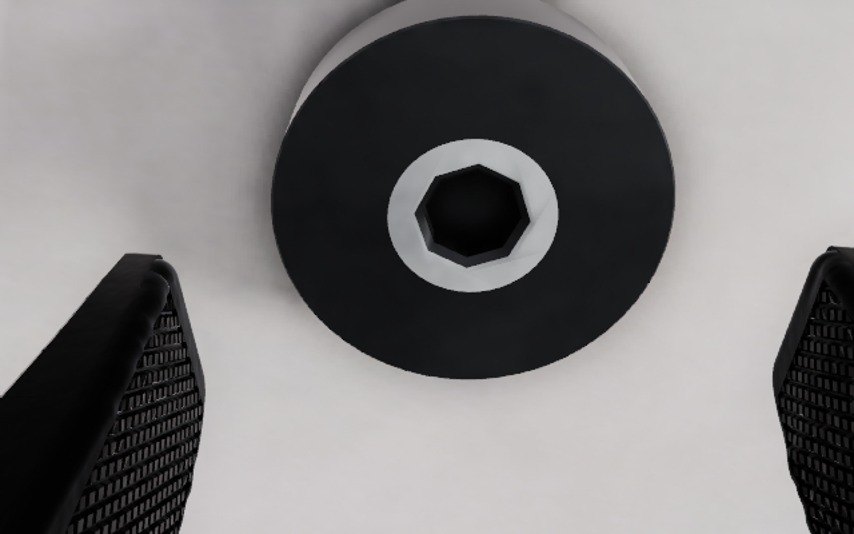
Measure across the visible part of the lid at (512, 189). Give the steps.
Real span ≈ 5.1 cm
Opposite edges: (271, 189), (674, 189)
Apparent span = 674 − 271 = 403 px
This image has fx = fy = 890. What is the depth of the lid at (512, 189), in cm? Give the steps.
Distance = focal length × real span ÷ apparent span = 890 × 5.1 ÷ 403 = 11.3 cm
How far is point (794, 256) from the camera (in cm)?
13.4
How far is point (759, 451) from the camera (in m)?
0.15
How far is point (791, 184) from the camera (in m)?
0.13
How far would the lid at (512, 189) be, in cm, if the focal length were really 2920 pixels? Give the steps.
Distance = focal length × real span ÷ apparent span = 2920 × 5.1 ÷ 403 = 37.0 cm
